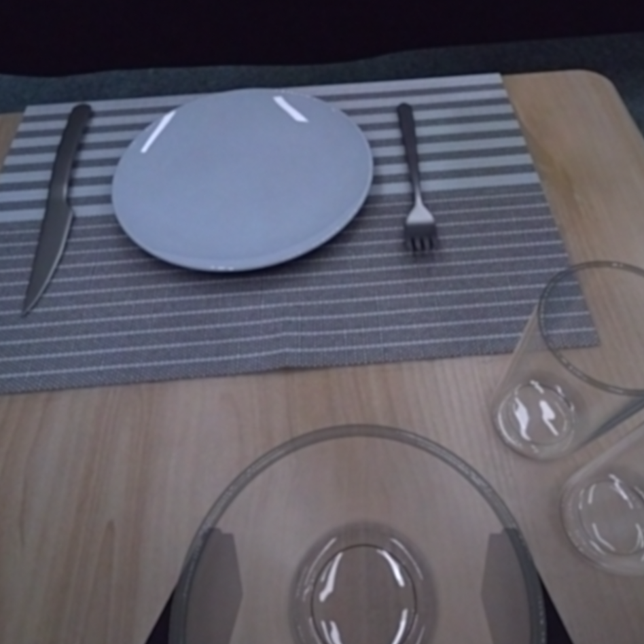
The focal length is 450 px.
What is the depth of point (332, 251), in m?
0.341
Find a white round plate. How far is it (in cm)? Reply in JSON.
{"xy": [181, 172], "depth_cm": 37.1}
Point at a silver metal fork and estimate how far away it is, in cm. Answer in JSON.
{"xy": [421, 223], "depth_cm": 34.9}
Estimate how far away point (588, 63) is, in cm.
146.0
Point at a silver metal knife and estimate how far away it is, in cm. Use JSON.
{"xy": [62, 220], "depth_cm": 35.6}
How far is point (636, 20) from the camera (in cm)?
114.8
